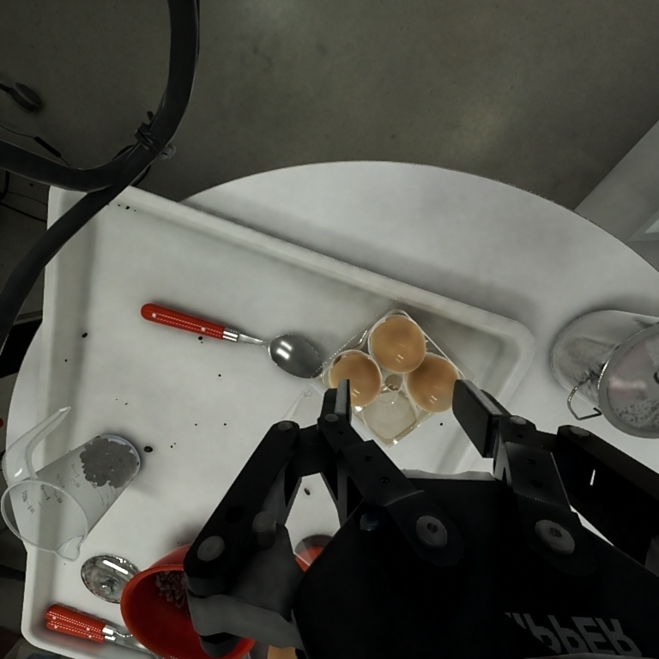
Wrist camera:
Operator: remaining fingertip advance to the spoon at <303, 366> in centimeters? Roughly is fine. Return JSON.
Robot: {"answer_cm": 11}
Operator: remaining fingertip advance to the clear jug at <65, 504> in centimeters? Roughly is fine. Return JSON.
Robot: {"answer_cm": 8}
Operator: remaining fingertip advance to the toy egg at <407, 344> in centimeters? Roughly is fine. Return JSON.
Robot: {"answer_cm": 6}
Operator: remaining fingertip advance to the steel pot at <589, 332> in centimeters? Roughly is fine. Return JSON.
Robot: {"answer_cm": 10}
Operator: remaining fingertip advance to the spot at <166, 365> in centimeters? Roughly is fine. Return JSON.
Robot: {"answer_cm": 13}
